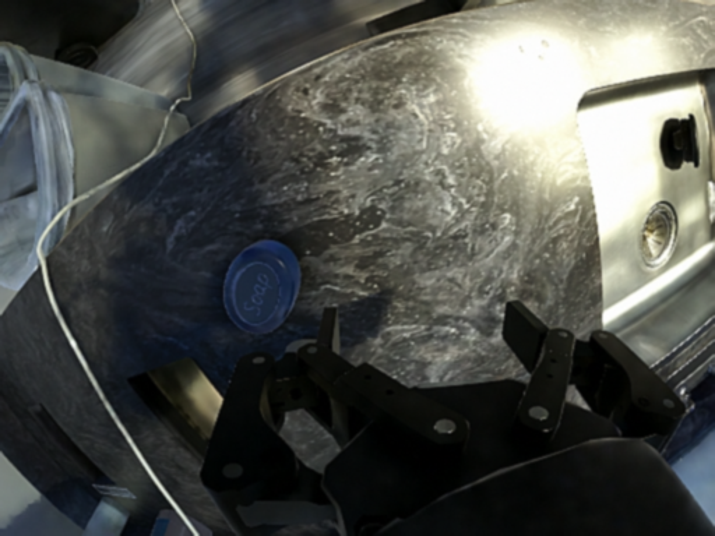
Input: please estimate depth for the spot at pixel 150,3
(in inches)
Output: About 30.7 in.
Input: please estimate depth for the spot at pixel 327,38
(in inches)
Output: About 34.7 in.
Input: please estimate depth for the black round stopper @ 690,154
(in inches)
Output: About 11.0 in.
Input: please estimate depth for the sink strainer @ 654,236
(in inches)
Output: About 16.0 in.
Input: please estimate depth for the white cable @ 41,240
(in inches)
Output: About 9.6 in.
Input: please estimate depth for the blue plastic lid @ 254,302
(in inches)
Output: About 9.3 in.
